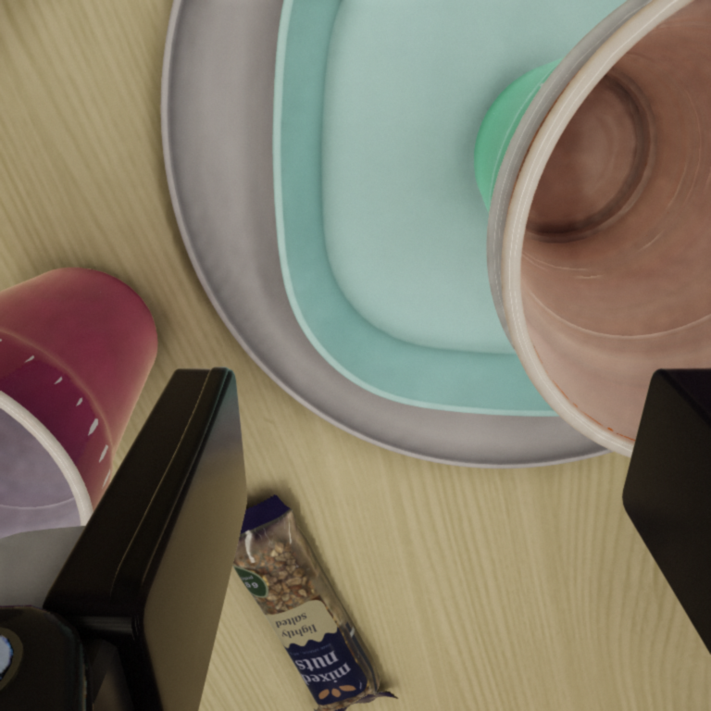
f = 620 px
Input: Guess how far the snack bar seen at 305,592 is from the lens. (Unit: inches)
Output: About 12.2 in from the camera.
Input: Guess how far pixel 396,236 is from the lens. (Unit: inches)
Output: About 9.3 in from the camera.
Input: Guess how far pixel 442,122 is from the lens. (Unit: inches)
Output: About 8.6 in from the camera.
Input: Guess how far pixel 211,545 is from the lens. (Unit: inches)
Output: About 2.4 in from the camera.
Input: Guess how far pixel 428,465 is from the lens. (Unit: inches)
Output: About 11.6 in from the camera.
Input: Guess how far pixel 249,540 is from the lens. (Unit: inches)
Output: About 11.7 in from the camera.
